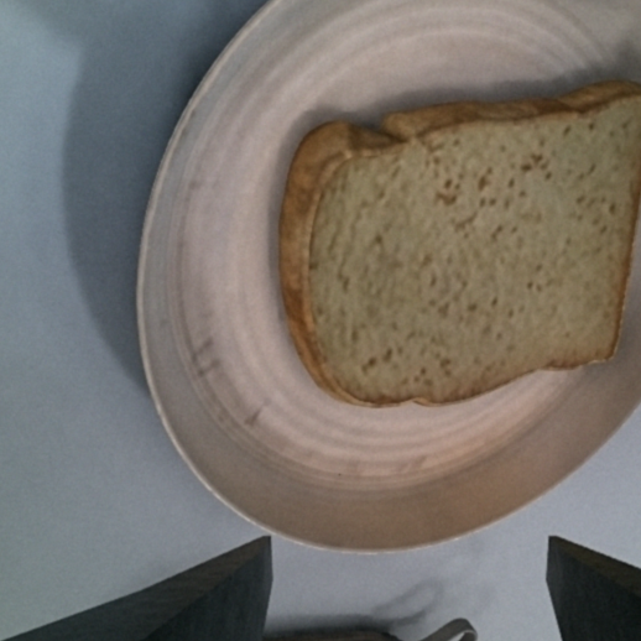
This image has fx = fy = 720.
Operator: Per the end effector's camera, does it need to go up or down to point at the point at (x=183, y=161)?
Robot: up
Operator: Which way is the point at (x=86, y=161), left or right of the gripper jaws?
Robot: left
Operator: Is the tool tip left of the point at (x=26, y=524)? Answer yes or no.
Robot: no
Operator: Lateral offset, tool tip to the point at (x=183, y=161), in millimeters?
Robot: left 63 mm
Operator: Along the approach direction, how far must the gripper still advance to reach the point at (x=183, y=161), in millimeters?
Robot: about 87 mm
